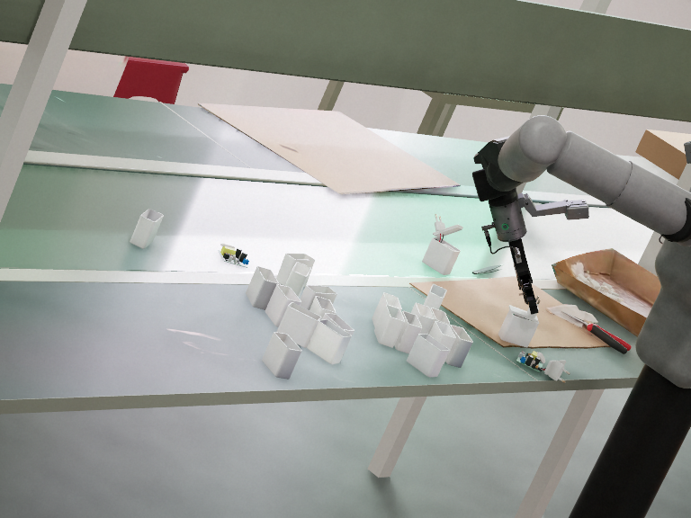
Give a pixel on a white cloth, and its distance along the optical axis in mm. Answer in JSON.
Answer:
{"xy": [575, 309], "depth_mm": 4954}

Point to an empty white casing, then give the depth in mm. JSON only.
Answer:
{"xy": [293, 325], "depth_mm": 4133}

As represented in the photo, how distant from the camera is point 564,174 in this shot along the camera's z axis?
4159 millimetres

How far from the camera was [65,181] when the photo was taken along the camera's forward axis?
174.87 inches

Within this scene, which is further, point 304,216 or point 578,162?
point 304,216

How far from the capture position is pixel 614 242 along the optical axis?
5607 millimetres

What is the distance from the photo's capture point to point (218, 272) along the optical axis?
432.8 cm

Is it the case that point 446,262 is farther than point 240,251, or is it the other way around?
point 446,262

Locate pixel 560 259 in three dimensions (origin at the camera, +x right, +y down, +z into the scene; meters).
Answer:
(0.475, 0.001, 5.292)

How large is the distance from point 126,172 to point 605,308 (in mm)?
1074

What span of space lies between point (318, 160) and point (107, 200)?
0.865m

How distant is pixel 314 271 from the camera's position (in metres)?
4.548

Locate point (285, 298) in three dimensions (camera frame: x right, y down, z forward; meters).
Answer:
(-0.104, 0.068, 4.166)

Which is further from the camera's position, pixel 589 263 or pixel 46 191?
pixel 589 263

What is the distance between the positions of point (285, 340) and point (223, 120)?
4.178ft

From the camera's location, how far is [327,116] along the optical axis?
18.180 ft

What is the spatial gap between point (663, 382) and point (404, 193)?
101.8 centimetres

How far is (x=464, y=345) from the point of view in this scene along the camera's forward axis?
4347 mm

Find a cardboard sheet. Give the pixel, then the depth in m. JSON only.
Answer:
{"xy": [369, 162], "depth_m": 5.340}

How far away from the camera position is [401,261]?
4.821 meters
